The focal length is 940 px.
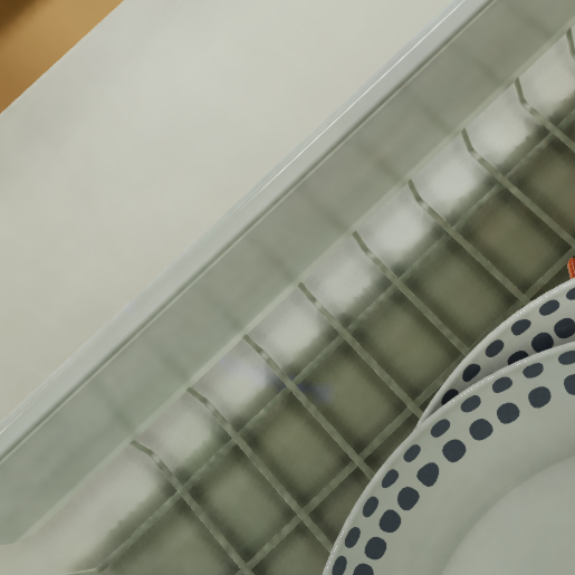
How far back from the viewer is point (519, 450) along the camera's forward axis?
1.133 feet

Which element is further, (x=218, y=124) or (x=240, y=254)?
(x=218, y=124)

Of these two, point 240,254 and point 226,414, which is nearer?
point 240,254

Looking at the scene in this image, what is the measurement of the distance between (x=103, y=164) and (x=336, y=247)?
0.457ft

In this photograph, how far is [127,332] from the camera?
1.047 feet

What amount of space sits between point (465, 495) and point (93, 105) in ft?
0.919

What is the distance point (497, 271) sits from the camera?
431 millimetres

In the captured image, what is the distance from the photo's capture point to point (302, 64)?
0.477 m

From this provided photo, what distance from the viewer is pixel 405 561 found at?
0.344 meters

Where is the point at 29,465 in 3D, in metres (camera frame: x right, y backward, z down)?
(-0.095, -0.347, 0.065)

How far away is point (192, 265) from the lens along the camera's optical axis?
320mm

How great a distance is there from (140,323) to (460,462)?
0.416 ft

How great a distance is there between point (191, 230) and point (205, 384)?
0.254ft

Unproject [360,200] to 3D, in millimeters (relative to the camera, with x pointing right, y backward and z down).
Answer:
(30, -393, -37)

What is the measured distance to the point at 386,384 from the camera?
1.435 ft

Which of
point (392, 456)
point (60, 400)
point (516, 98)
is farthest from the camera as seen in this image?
point (516, 98)

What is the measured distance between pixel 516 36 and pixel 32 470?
0.836ft

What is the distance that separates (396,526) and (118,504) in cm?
15.8

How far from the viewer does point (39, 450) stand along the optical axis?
34.3 centimetres

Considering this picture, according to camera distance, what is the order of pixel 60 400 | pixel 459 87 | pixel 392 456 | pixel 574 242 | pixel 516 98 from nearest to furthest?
pixel 60 400, pixel 392 456, pixel 459 87, pixel 574 242, pixel 516 98

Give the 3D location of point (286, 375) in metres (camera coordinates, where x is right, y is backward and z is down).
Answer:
(-0.001, -0.438, 0.041)

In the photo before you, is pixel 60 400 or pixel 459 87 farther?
pixel 459 87

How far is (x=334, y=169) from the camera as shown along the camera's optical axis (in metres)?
0.342
